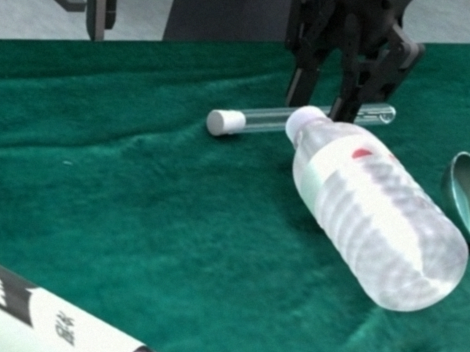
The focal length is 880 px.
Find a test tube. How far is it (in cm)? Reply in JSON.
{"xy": [263, 116], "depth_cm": 73.0}
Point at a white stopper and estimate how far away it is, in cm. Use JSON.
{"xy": [218, 119], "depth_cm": 70.8}
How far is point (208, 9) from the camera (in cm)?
115.3
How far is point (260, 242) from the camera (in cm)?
59.6
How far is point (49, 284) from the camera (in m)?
0.503
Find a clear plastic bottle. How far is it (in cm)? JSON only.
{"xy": [354, 195], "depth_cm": 56.9}
